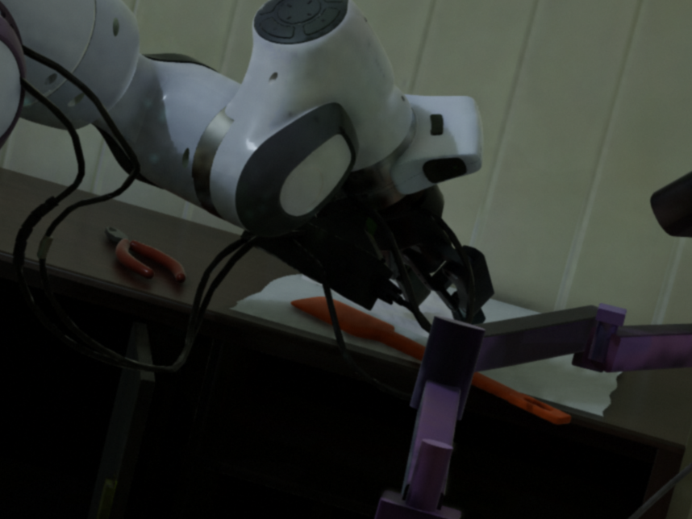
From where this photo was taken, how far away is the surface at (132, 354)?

2.4 m.

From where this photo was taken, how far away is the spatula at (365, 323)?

2.4 m.

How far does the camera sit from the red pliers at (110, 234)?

2.5 m.

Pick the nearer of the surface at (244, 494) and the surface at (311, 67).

The surface at (311, 67).

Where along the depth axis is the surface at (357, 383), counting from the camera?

2.6 m.

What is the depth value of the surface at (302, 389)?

2.7 m.

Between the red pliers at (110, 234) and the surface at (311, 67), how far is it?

0.4 m.

